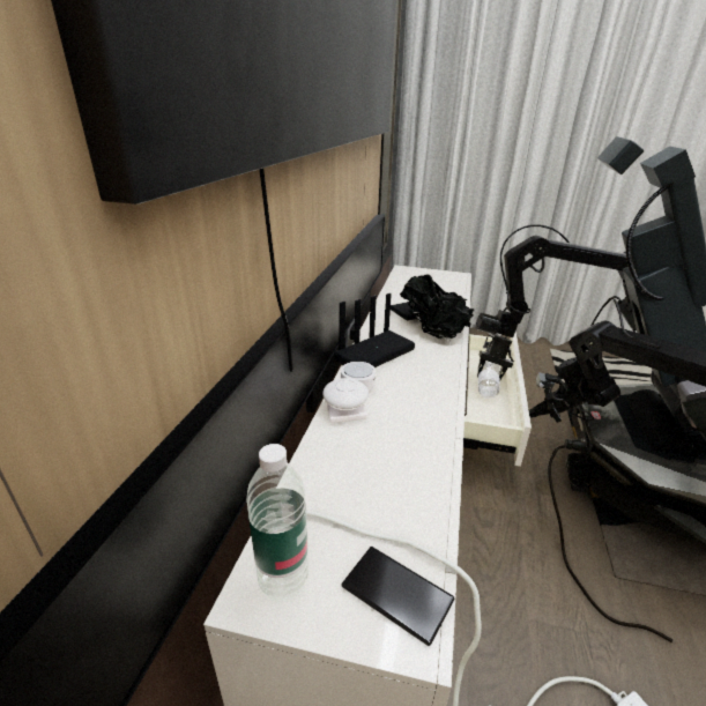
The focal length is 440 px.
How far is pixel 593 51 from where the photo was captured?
5.174ft

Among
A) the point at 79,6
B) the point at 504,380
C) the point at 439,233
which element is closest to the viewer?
the point at 79,6

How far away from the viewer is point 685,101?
5.309 ft

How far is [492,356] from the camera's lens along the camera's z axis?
140.8 centimetres

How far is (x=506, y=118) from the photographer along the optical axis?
1.788 metres

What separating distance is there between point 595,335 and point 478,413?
1.535ft

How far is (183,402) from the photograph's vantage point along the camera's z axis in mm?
585

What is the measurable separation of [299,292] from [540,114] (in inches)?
55.04

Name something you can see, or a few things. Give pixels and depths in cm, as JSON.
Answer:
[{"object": "black wi-fi router", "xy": [394, 342], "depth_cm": 117.6}, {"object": "clear water bottle", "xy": [269, 526], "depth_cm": 51.1}, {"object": "black smartphone", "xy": [410, 612], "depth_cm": 57.3}, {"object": "white cabinet", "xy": [453, 556], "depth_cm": 65.3}]

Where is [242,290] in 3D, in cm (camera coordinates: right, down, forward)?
(-17.1, -9.7, 70.0)

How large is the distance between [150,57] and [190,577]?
0.596 meters

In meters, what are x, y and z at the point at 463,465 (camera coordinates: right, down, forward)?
(0.362, 0.364, 1.424)

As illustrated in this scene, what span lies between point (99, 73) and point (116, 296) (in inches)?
7.43

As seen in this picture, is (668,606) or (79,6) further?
(668,606)

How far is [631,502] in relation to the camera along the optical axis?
114.1 cm

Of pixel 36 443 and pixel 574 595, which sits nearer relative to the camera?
pixel 36 443

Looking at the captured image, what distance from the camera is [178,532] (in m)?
0.561

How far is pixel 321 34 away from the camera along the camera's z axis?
0.769 meters
